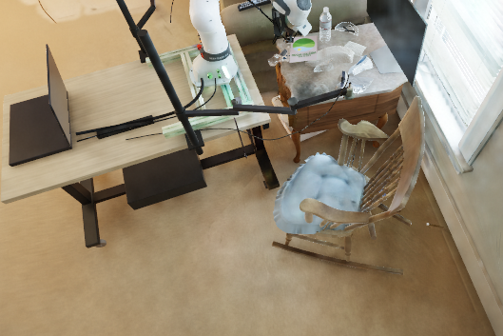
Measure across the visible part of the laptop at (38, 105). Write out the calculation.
True span ≈ 29.6 cm
Edges: (9, 105), (69, 105)
Span in pixels = 69 - 9 = 60 px
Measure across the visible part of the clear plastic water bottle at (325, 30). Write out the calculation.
True span ≈ 16.7 cm
Edges: (325, 12), (325, 42)
Span in pixels = 42 - 12 = 30 px
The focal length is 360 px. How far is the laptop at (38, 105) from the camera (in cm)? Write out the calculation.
Distance from the camera = focal length · true span / span in pixels = 360 · 29.6 / 60 = 177.6 cm
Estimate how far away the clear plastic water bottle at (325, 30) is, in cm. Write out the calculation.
Distance from the camera = focal length · true span / span in pixels = 360 · 16.7 / 30 = 200.4 cm
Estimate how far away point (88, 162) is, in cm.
157.0
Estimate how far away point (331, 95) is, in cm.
135.0
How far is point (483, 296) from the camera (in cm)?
186.8
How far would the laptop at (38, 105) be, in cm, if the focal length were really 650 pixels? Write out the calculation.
Distance from the camera = focal length · true span / span in pixels = 650 · 29.6 / 60 = 320.7 cm
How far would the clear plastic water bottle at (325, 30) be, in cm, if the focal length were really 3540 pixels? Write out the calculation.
Distance from the camera = focal length · true span / span in pixels = 3540 · 16.7 / 30 = 1970.6 cm
